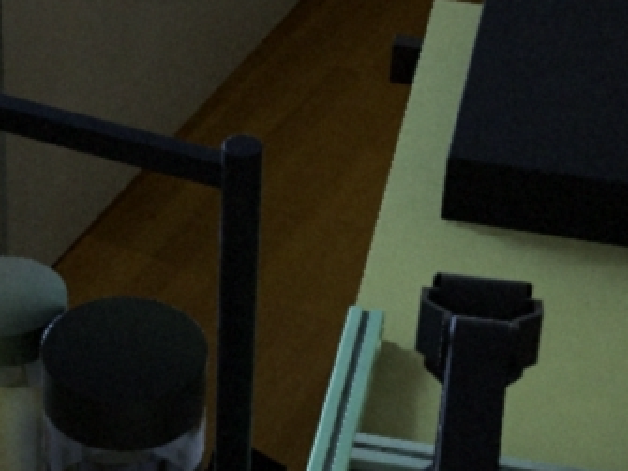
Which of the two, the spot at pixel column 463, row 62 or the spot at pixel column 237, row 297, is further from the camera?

The spot at pixel column 463, row 62

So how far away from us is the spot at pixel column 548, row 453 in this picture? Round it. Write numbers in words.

Seven feet

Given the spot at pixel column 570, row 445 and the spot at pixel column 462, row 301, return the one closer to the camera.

The spot at pixel column 462, row 301

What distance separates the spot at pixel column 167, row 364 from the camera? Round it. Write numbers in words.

Two feet

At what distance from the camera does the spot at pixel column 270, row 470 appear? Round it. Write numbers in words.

Seven feet

